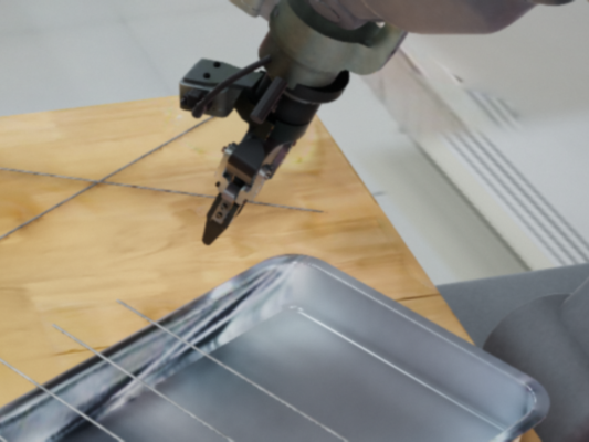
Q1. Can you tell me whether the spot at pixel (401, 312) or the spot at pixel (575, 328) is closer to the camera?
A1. The spot at pixel (401, 312).

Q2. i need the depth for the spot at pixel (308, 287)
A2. 1.72 m.

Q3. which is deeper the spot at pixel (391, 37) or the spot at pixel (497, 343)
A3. The spot at pixel (497, 343).

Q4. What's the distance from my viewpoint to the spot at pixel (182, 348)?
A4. 1.65 m.

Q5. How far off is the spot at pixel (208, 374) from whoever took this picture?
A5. 1.65 m.

